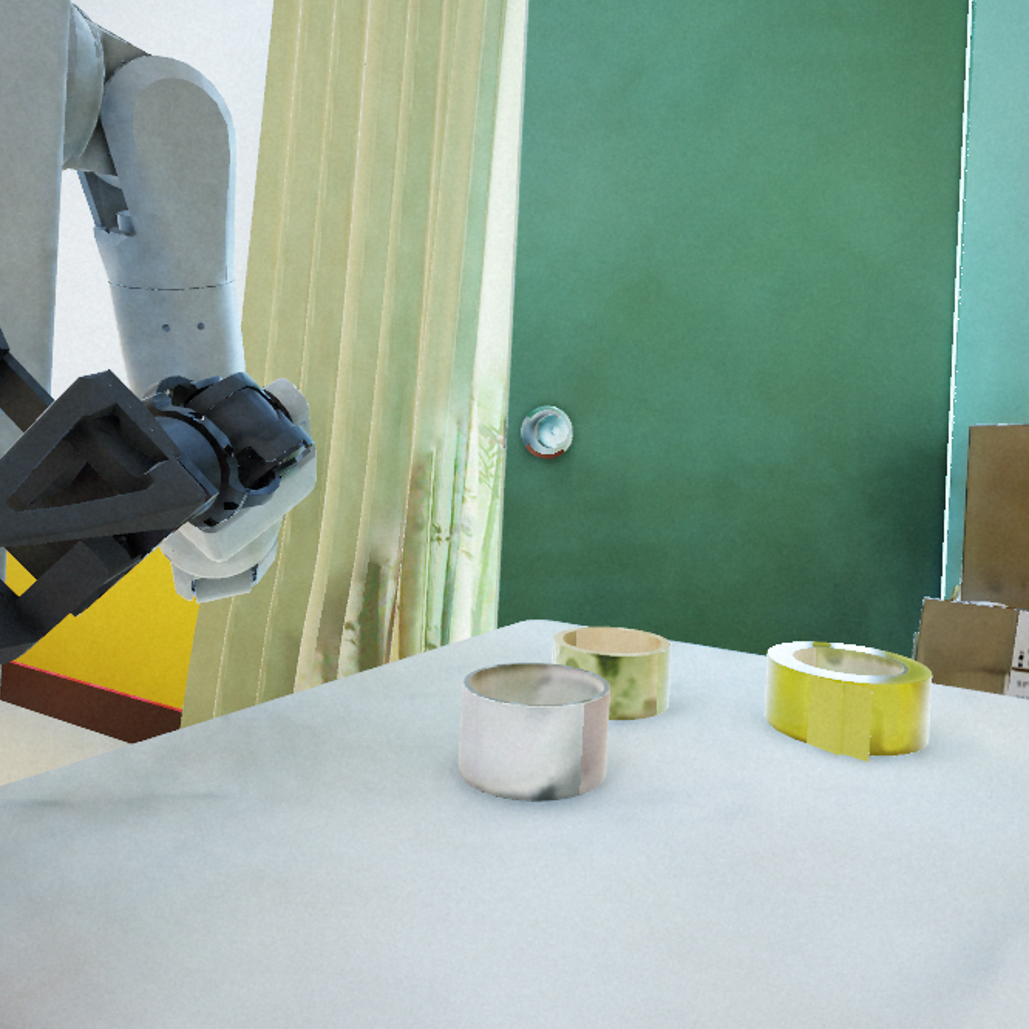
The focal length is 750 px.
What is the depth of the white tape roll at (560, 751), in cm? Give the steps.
Real size: about 8.1 cm
Opposite edges: (460, 728), (606, 735)
Apparent size = sqrt((606 - 460)^2 + (735 - 728)^2) = 146 px
Distance from the camera = focal length * real size / apparent size = 750 * 8.1 / 146 = 41.6 cm
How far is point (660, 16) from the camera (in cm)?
122.1
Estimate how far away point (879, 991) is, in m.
0.264
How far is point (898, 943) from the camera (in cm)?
29.1
